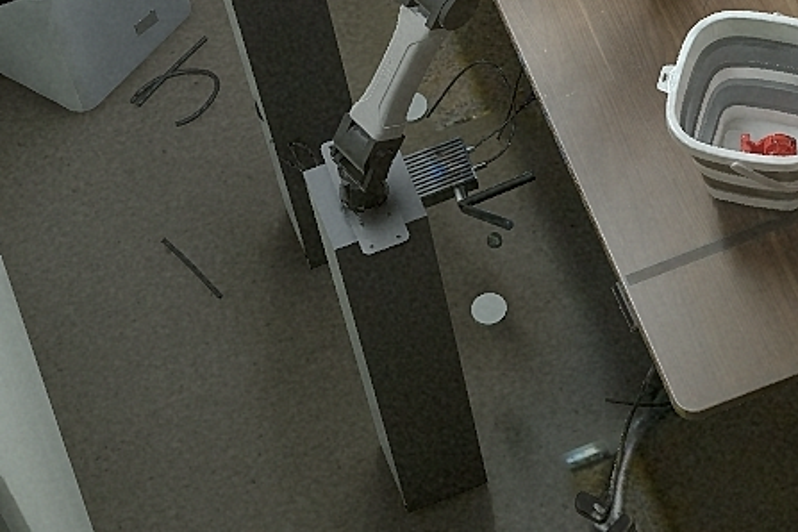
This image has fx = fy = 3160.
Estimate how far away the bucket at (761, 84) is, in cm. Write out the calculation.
Real span ≈ 27.6 cm
Edge pixels: (718, 197), (779, 12)
Span in the image = √((779 - 718)² + (197 - 12)²) = 195 px
Depth = focal length × real span / span in the image = 3160 × 27.6 / 195 = 447.3 cm
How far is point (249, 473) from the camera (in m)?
5.24
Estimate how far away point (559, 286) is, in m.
5.38
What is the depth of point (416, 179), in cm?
512.0
